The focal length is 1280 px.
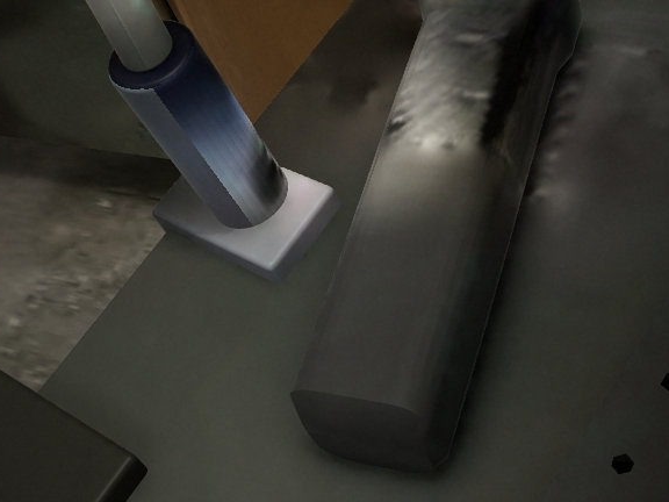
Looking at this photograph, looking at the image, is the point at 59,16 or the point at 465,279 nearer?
the point at 465,279

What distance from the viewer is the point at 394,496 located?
1.127ft

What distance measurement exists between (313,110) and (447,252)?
108mm

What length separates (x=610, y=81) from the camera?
0.40 metres

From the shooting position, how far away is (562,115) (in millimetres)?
398

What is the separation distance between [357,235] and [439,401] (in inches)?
2.13

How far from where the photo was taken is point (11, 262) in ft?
5.03

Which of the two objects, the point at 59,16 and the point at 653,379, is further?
the point at 59,16

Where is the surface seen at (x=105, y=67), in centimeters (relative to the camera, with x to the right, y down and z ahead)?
(-22.8, -18.2, 127.1)

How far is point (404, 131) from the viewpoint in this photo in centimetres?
36.7

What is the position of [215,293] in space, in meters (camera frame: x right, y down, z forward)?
(-0.037, 0.013, 0.399)

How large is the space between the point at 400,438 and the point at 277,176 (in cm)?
10.4

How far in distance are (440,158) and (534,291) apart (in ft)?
0.15

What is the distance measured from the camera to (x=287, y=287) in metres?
0.39

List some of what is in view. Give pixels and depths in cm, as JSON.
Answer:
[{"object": "dark grey bar", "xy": [503, 67], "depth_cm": 37.0}]

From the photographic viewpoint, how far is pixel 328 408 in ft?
1.08

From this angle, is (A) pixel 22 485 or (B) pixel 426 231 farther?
(A) pixel 22 485

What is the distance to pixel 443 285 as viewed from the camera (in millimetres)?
336
